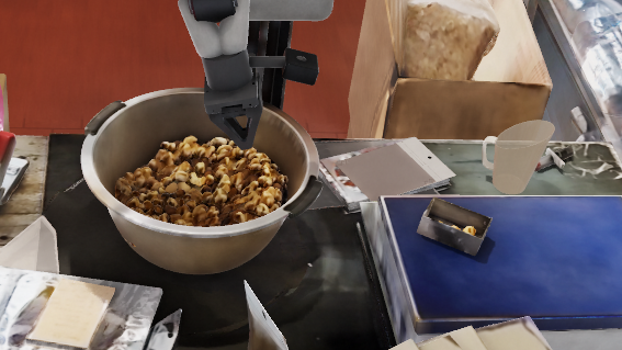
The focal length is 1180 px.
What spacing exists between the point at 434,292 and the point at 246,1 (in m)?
0.409

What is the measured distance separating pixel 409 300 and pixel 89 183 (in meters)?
0.416

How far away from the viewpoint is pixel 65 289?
145.7 centimetres

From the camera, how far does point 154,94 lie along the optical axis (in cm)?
159.5

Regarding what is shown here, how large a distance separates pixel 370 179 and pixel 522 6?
2.446 ft

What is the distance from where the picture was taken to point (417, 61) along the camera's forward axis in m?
2.123

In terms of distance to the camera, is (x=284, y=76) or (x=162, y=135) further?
(x=162, y=135)

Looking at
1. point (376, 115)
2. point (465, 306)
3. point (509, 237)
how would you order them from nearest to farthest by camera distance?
point (465, 306), point (509, 237), point (376, 115)

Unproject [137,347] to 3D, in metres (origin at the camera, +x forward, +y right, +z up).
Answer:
(1.402, -0.207, -0.206)

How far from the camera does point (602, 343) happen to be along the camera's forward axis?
1409mm

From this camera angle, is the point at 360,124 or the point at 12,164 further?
the point at 360,124

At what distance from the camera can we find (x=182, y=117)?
1.618 m

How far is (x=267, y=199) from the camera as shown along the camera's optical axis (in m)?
1.526

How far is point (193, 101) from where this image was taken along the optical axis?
1.612 meters

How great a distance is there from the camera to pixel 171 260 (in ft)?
4.805

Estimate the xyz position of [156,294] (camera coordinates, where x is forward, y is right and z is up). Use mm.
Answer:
(1473, -194, -150)

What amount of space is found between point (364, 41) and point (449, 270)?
1123 millimetres
